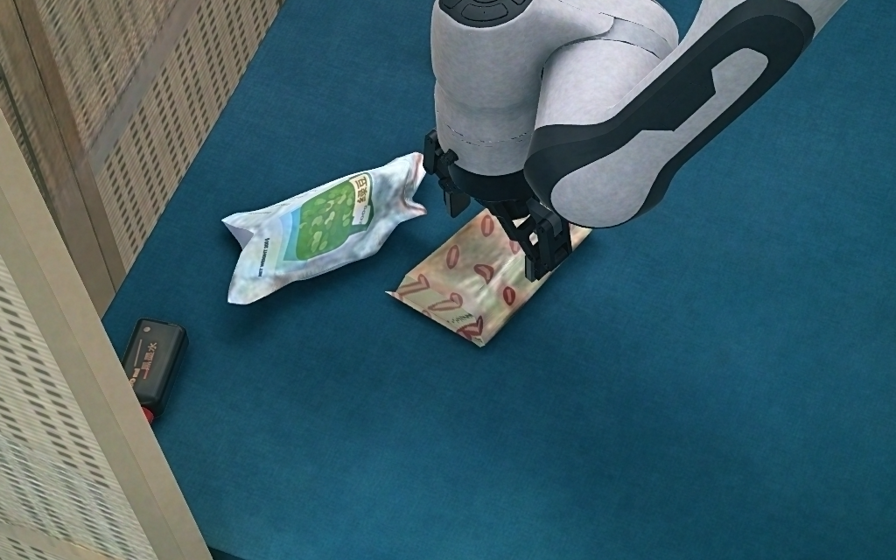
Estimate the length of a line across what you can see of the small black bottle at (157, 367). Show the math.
True span ~ 4.8 cm
Opposite edges: (123, 356), (177, 375)
Apparent span = sqrt((177 - 123)**2 + (375 - 356)**2) = 57 px
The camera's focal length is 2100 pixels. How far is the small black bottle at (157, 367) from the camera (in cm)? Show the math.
Distance = focal length * true span / apparent span = 2100 * 4.8 / 57 = 176.8 cm
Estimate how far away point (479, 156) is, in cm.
158.4
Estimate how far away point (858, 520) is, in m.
1.676
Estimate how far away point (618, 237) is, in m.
1.824
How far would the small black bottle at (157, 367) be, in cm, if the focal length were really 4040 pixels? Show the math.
Distance = focal length * true span / apparent span = 4040 * 4.8 / 57 = 340.2 cm
